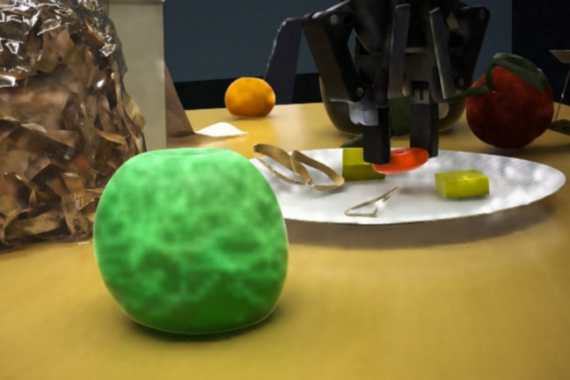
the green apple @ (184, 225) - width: 8 cm
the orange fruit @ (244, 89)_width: 7 cm
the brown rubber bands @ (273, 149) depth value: 54 cm
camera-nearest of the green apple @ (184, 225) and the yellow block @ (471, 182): The green apple
